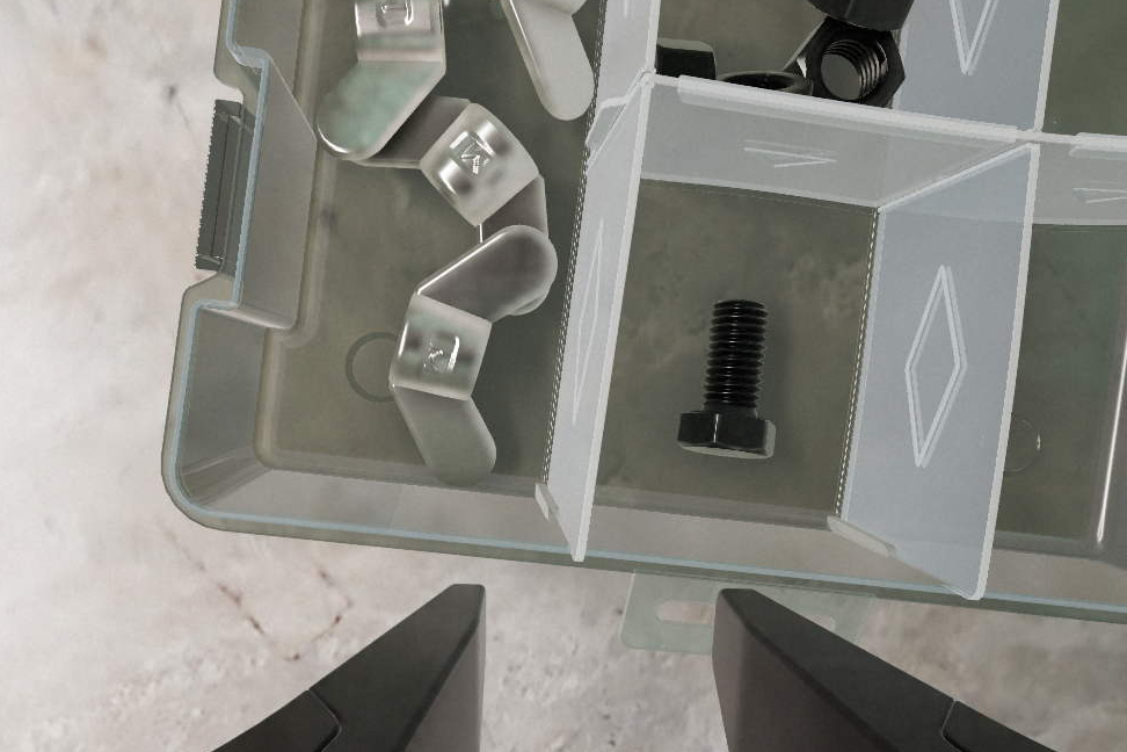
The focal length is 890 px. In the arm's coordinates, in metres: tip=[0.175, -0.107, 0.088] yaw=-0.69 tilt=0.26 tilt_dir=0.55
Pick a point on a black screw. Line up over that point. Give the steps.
Black screw: at (741, 320)
Where the gripper would land: (561, 564)
Gap right in the picture ~ 0.040 m
Gap up in the picture ~ 0.043 m
Picture right, in the arm's axes = (cos(yaw), sin(yaw)) = (cos(-0.69), sin(-0.69)) = (0.771, -0.637)
Picture up, in the arm's axes = (-sin(yaw), cos(yaw)) = (0.637, 0.771)
Move = gap right * picture right + gap up * picture up = 0.040 * (0.771, -0.637) + 0.043 * (0.637, 0.771) = (0.058, 0.008) m
New position = tip + move = (0.175, -0.107) + (0.058, 0.008) = (0.233, -0.099) m
Length of the move = sqrt(0.058**2 + 0.008**2) = 0.059 m
Already lined up (within 0.02 m)? 0.059 >= 0.02, so no
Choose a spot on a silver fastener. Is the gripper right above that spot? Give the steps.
Silver fastener: at (451, 449)
Where the gripper would land: (561, 564)
Gap right in the picture ~ -0.019 m
Gap up in the picture ~ 0.017 m
Picture right, in the arm's axes = (cos(yaw), sin(yaw)) = (cos(-0.69), sin(-0.69)) = (0.771, -0.637)
Picture up, in the arm's axes = (-sin(yaw), cos(yaw)) = (0.637, 0.771)
Move = gap right * picture right + gap up * picture up = -0.019 * (0.771, -0.637) + 0.017 * (0.637, 0.771) = (-0.004, 0.025) m
New position = tip + move = (0.175, -0.107) + (-0.004, 0.025) = (0.171, -0.082) m
Length of the move = sqrt((-0.004)**2 + 0.025**2) = 0.025 m
Lined up (within 0.02 m)? 0.025 >= 0.02, so no
